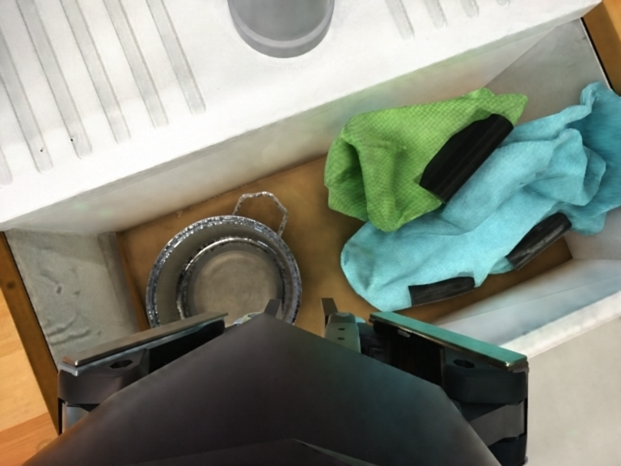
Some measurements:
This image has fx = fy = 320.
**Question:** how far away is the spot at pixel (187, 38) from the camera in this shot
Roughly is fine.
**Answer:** 15 cm

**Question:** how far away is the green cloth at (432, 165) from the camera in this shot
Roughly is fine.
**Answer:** 17 cm

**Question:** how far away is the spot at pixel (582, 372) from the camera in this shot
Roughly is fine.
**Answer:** 75 cm

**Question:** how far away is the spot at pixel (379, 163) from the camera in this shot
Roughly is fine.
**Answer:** 16 cm

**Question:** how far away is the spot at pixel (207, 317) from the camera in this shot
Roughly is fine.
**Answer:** 13 cm

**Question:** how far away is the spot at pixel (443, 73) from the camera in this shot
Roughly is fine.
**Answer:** 19 cm

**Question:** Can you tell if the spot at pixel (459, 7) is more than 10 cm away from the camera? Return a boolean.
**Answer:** True

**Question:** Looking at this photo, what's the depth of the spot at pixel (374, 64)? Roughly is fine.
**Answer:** 16 cm

